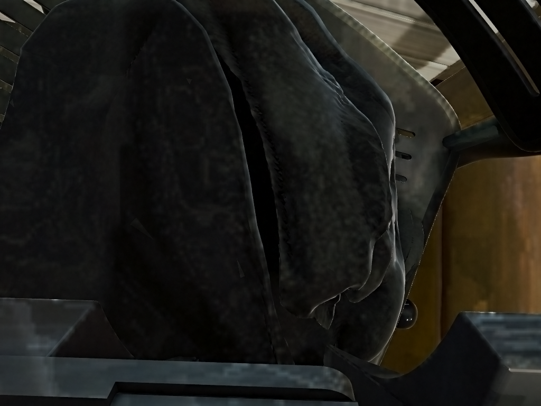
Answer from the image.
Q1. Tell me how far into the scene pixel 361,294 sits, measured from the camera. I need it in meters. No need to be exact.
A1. 0.16

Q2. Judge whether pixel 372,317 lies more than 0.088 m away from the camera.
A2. yes

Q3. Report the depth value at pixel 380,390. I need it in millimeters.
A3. 79

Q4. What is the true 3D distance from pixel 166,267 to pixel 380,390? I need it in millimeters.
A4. 80

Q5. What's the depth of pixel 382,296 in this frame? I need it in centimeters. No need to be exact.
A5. 21

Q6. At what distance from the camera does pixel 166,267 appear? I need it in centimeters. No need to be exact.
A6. 11

